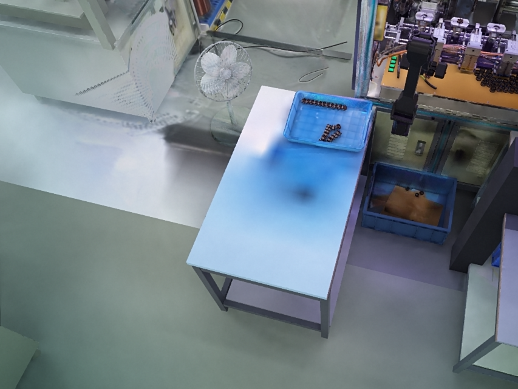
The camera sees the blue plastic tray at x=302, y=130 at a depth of 2.22 metres.
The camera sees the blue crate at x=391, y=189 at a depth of 2.86 metres.
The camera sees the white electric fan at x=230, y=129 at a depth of 3.10 metres.
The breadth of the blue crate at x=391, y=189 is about 0.48 metres.
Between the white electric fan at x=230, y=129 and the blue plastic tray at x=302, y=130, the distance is 1.01 metres.
